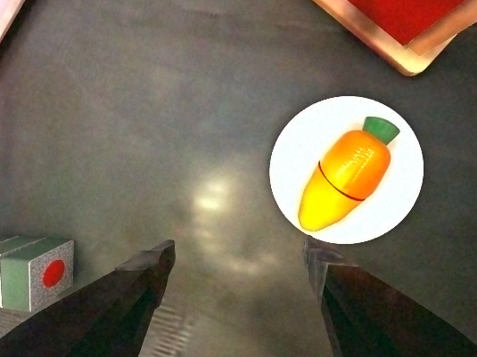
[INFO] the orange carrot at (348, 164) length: 1.9 in
